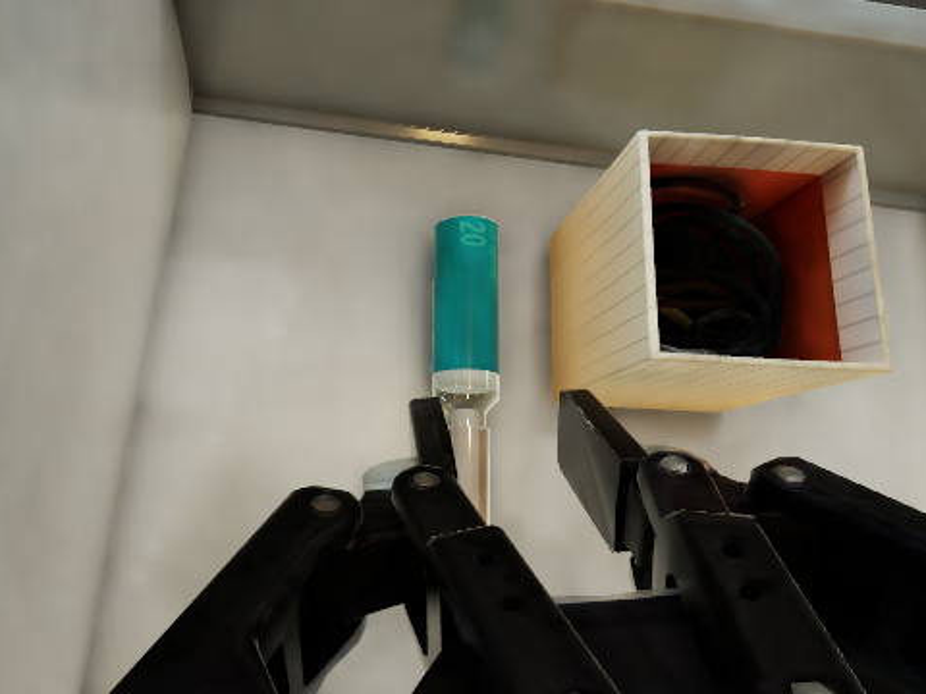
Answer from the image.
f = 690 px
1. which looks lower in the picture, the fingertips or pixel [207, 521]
Pixel [207, 521]
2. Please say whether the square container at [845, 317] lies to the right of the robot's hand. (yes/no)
Yes
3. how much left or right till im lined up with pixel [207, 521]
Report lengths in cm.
9 to the left
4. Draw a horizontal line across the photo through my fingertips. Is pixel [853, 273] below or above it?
Above
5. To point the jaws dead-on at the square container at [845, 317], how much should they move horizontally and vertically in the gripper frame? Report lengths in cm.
10 to the right / 2 up
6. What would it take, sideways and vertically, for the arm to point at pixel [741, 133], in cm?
11 to the right / 7 up
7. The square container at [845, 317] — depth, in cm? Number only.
19
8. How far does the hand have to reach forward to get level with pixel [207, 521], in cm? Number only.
5
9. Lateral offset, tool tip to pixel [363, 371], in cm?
3 to the left
